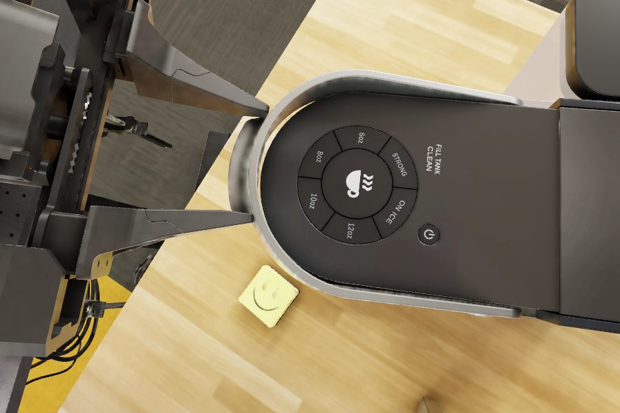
1. i wonder if the yellow whiteboard eraser is wider than 2.2 cm
Yes.
2. The yellow whiteboard eraser — depth? In centimetres, please. Round it.
It's roughly 53 cm from the lens.
